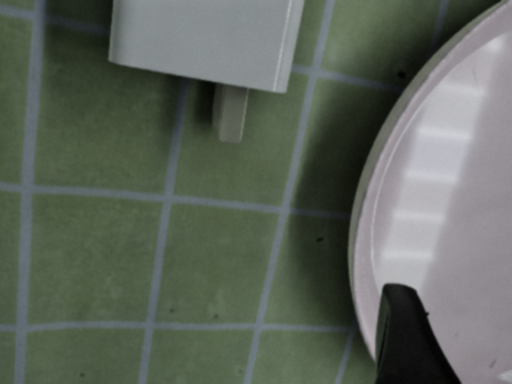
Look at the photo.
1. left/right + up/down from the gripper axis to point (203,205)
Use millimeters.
72mm left, 13mm up
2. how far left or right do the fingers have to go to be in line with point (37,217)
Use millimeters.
118mm left
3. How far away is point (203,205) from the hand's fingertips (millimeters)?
86mm
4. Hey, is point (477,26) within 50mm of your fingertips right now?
nope
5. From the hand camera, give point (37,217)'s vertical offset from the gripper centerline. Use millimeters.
16mm up
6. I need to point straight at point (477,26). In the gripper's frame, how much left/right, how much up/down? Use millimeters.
11mm right, 69mm up
